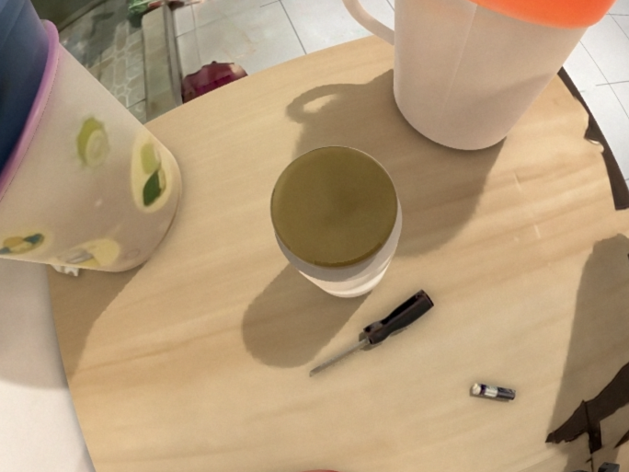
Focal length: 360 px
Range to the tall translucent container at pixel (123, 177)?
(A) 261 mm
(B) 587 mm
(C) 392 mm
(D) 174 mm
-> (A) 261 mm
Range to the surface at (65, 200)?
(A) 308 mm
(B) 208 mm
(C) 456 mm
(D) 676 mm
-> (B) 208 mm
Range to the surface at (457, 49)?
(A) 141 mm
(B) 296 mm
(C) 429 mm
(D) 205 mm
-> (D) 205 mm
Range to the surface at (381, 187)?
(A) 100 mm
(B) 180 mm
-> (B) 180 mm
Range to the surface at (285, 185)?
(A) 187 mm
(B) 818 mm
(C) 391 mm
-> (A) 187 mm
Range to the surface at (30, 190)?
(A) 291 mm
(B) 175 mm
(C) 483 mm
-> (B) 175 mm
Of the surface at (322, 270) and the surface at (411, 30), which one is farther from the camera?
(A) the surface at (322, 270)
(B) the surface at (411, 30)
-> (B) the surface at (411, 30)
